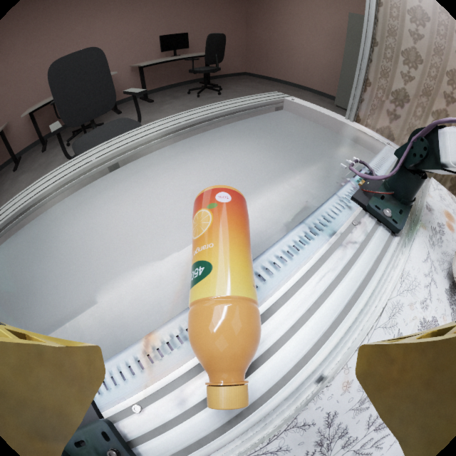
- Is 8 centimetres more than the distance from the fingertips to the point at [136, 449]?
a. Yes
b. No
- b
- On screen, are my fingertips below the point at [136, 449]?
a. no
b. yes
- a
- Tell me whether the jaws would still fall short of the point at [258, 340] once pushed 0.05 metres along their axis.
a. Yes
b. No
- a
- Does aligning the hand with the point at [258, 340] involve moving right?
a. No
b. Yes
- b
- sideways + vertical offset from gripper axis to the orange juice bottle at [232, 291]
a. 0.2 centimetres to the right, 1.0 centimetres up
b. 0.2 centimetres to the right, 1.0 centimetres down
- a
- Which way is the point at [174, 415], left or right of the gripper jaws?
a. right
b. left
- b
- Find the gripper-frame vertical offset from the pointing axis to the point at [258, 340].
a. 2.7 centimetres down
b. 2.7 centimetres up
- a
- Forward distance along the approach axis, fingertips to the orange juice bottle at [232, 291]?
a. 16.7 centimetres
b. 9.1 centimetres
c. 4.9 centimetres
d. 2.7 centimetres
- b
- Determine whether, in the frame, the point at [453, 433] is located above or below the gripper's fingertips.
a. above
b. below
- b
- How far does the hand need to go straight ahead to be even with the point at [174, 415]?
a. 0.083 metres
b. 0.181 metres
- a
